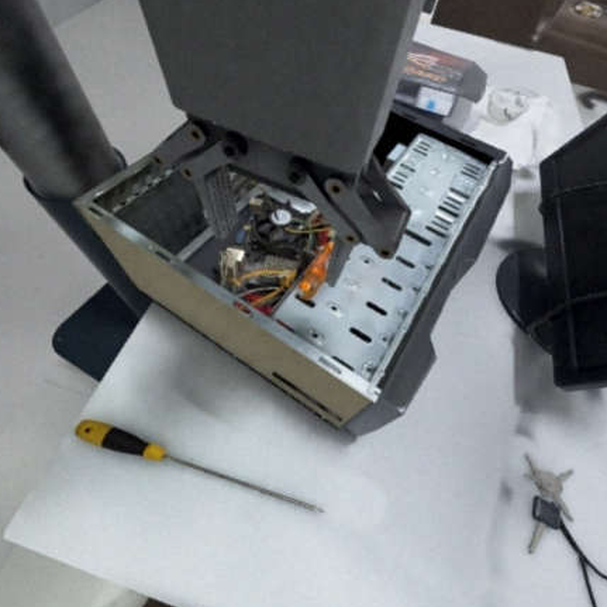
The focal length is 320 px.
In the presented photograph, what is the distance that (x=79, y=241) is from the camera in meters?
0.598

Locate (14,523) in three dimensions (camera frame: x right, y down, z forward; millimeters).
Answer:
(-311, 237, 361)

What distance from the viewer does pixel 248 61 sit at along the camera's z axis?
11.1 centimetres

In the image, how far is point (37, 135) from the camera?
0.428m

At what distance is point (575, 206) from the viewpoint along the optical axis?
0.481 meters

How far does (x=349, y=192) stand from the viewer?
0.144 m

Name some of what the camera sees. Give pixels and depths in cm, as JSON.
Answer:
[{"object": "translucent plastic tub", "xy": [500, 114], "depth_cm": 70.9}]

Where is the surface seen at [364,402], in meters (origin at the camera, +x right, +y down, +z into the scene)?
(0.055, 0.088, 0.284)

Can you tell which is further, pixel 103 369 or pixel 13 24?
pixel 103 369

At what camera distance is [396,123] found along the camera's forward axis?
1.636 feet

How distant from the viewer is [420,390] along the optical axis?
17.95 inches

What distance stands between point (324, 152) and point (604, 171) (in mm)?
579

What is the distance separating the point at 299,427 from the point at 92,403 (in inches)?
10.58

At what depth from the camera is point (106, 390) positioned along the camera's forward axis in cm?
43.1

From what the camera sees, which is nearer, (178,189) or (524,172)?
(178,189)

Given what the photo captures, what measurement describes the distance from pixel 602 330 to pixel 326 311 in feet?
1.118

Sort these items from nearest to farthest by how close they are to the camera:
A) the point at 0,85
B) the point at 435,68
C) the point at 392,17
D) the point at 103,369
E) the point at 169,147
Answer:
1. the point at 392,17
2. the point at 169,147
3. the point at 0,85
4. the point at 435,68
5. the point at 103,369

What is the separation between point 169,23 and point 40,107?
1.415 ft
